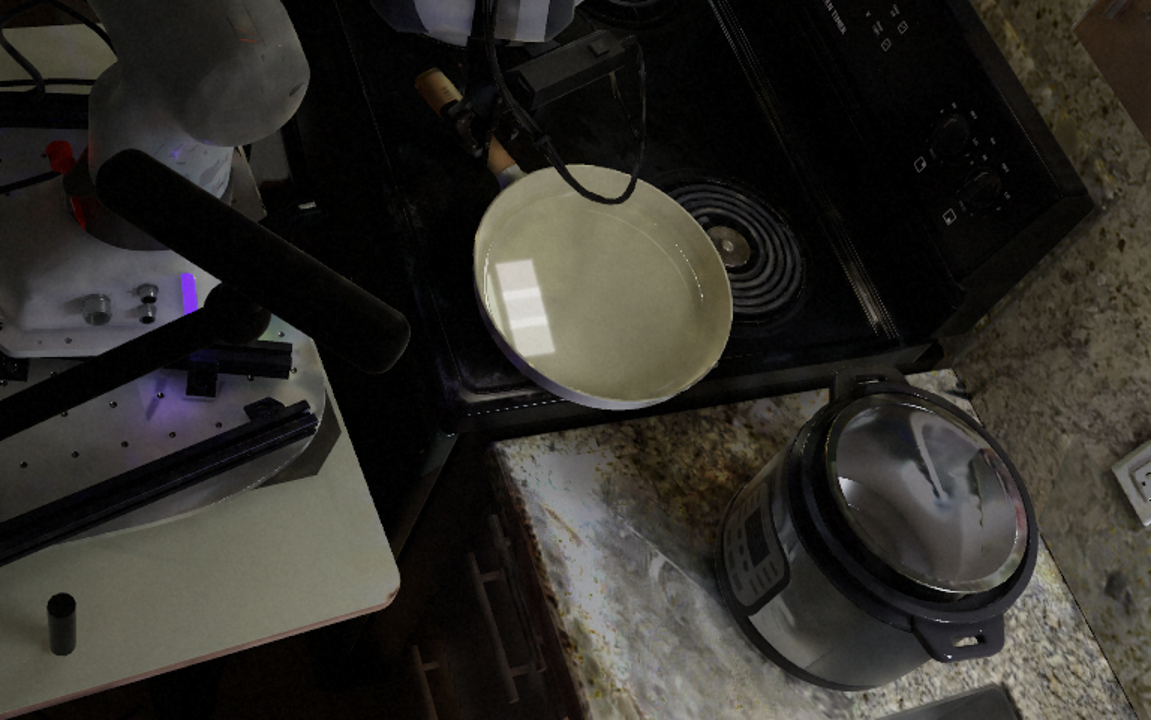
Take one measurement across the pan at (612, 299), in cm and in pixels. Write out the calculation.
True span ≈ 28.6 cm
Edges: (473, 252), (731, 327)
Apparent span = √((731 − 473)² + (327 − 252)²) = 269 px
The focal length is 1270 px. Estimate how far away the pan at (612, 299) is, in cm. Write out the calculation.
Distance from the camera = focal length × true span / apparent span = 1270 × 28.6 / 269 = 135.0 cm
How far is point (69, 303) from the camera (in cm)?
105.3
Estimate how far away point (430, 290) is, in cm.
131.9
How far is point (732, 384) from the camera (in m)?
1.405
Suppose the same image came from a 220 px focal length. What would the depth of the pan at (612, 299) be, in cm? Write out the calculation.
Distance from the camera = focal length × true span / apparent span = 220 × 28.6 / 269 = 23.4 cm
